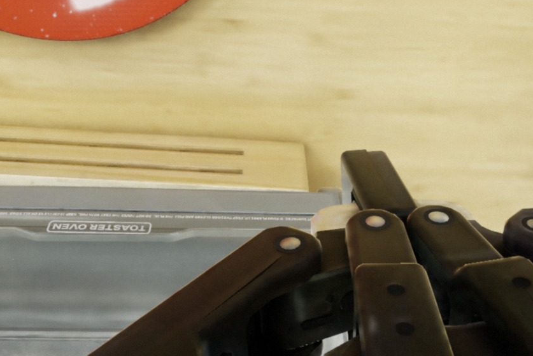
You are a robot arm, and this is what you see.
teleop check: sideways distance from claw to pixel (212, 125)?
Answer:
left 5.0 centimetres
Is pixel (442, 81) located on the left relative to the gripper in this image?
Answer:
no
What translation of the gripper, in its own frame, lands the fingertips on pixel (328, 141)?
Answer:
right 3.4 centimetres, then down 9.6 centimetres, then forward 27.2 centimetres
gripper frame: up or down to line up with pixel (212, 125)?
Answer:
down
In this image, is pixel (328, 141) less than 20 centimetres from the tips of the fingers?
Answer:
no
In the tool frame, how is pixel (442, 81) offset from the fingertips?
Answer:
right 11.2 centimetres, then down 4.9 centimetres, then forward 26.1 centimetres
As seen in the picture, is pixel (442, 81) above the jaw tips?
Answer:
yes
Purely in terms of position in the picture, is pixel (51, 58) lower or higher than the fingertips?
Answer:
higher
